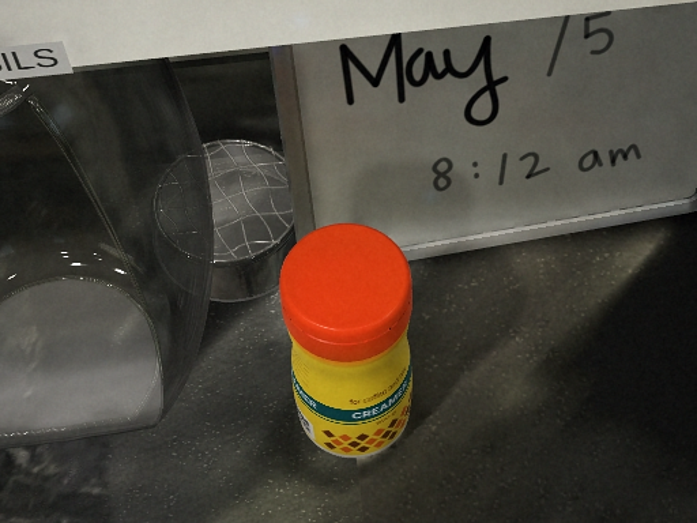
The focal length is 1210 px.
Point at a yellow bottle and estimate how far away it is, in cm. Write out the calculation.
Position in the image: (361, 424)
Opposite edges: (294, 396), (412, 389)
Size in the image = sqrt((412 - 294)^2 + (396 - 389)^2) = 118 px
Actual size: about 7.0 cm
Depth = focal length * actual size / size in the image = 1210 * 7.0 / 118 = 71.8 cm
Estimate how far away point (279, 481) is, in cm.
75.6
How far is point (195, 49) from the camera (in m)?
0.33
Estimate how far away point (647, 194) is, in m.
0.83
